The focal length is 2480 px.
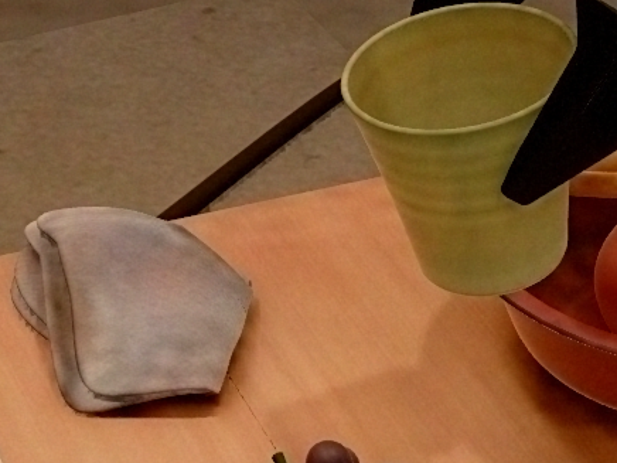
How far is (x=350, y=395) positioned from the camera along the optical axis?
945mm

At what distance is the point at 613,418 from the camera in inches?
36.98

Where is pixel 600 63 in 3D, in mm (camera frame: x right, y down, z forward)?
(90, -52, 766)

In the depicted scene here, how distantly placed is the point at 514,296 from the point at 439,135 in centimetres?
13.4

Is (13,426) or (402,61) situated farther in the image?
(13,426)

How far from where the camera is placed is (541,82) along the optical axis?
2.760ft

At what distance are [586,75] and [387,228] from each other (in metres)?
0.277

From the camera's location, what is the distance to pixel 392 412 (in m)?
0.937

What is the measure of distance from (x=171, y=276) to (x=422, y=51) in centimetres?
16.5

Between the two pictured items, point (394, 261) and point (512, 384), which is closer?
point (512, 384)

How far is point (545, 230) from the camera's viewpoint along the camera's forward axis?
2.707 feet

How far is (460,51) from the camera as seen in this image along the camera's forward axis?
0.850 meters

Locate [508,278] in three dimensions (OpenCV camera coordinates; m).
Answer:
(0.067, 0.016, 0.830)

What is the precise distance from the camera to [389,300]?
996mm

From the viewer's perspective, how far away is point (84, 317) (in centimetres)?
94.7

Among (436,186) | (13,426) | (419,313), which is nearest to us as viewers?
(436,186)

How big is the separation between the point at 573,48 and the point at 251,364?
0.216 metres
